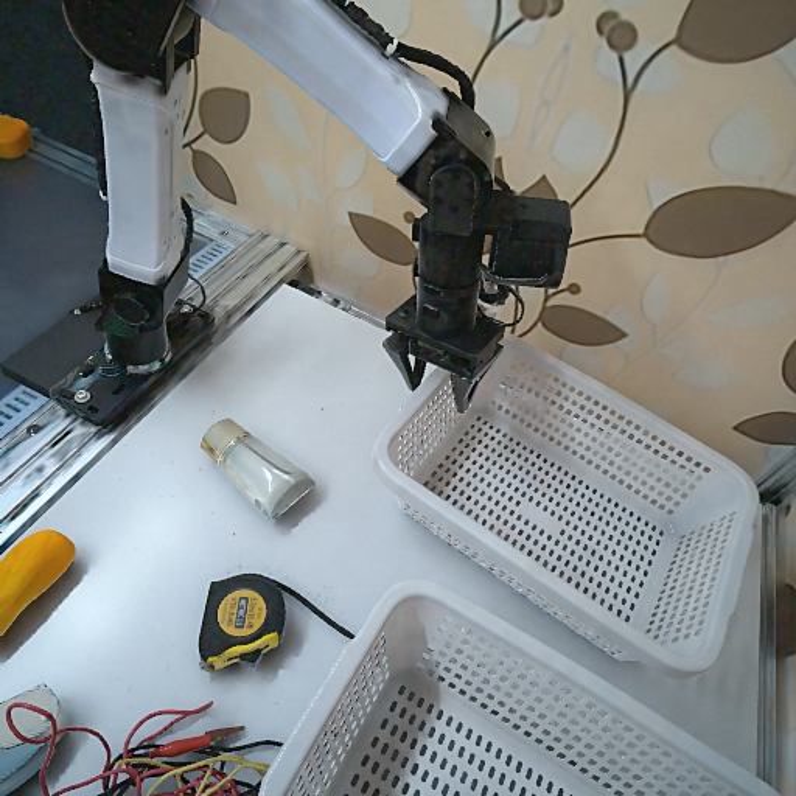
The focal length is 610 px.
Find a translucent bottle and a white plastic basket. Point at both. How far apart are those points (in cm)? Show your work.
Translucent bottle: at (246, 457), depth: about 61.1 cm
White plastic basket: at (515, 568), depth: about 52.4 cm
Gap across the image: about 26.7 cm
Depth gap = 61.1 - 52.4 = 8.7 cm
Total distance = sqrt(gap across the image^2 + depth gap^2) = sqrt(26.7^2 + 8.7^2) = 28.1 cm
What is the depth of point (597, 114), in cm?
62.7
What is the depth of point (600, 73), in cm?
60.3
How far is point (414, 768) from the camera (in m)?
0.50
